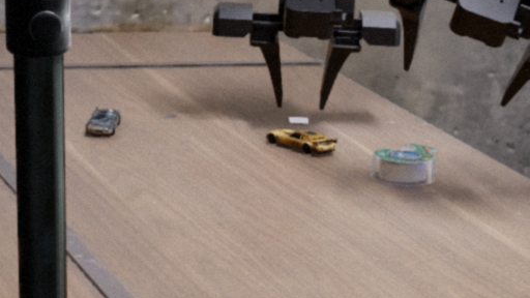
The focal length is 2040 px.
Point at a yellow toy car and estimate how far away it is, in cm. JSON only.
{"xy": [322, 143], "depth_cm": 192.1}
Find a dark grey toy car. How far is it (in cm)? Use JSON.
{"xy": [99, 126], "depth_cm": 195.9}
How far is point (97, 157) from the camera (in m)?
1.88
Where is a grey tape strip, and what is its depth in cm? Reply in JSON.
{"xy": [81, 256], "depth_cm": 154.5}
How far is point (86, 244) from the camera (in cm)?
158.6
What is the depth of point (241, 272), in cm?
152.8
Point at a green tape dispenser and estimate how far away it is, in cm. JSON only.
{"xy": [414, 160], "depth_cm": 181.7}
